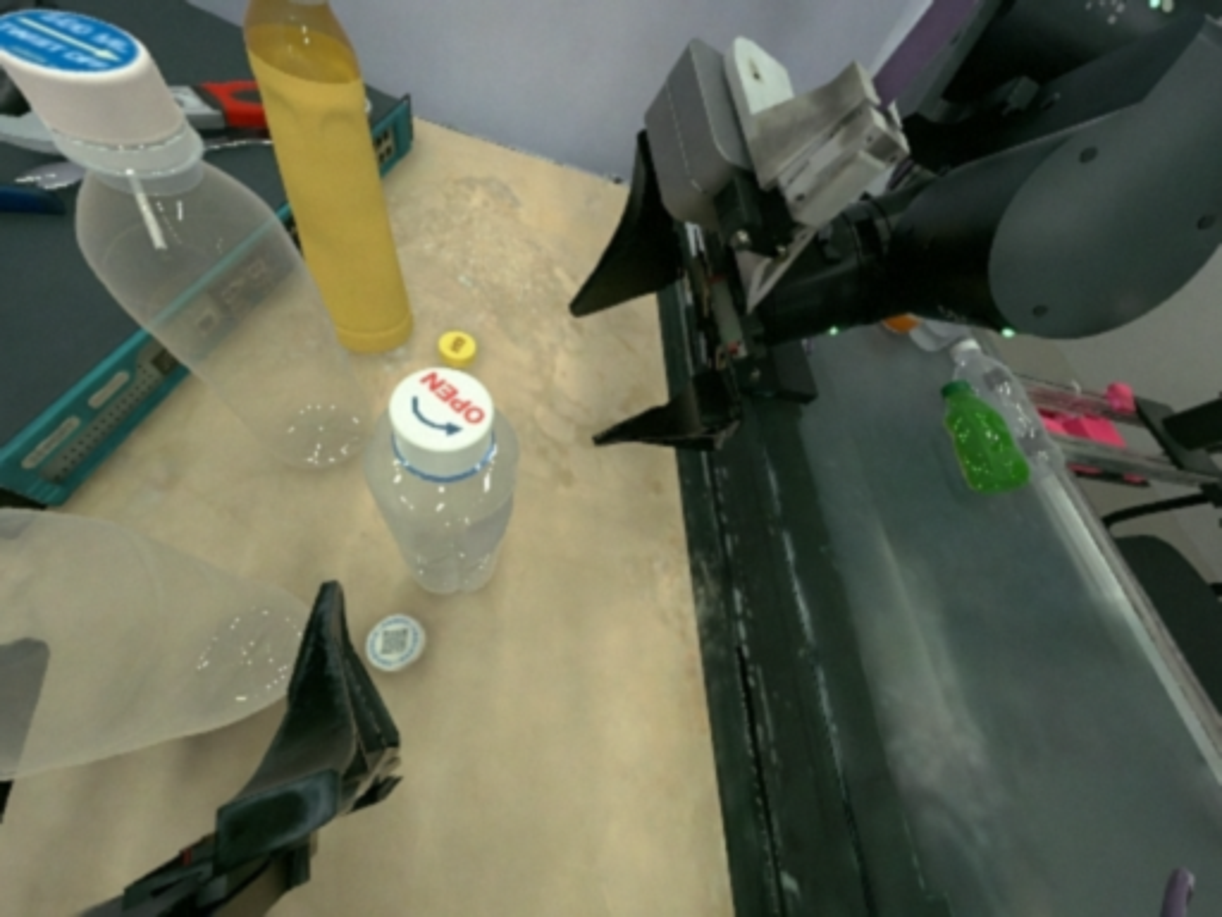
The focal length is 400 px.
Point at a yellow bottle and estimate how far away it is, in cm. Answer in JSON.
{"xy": [332, 96], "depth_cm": 19.0}
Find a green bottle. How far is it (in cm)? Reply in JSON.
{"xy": [967, 431], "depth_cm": 47.8}
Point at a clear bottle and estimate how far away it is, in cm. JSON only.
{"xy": [249, 354], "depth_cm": 17.1}
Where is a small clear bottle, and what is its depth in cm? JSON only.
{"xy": [414, 512], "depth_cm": 13.6}
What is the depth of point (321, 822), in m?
0.087
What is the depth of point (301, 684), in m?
0.133
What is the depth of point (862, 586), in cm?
37.1
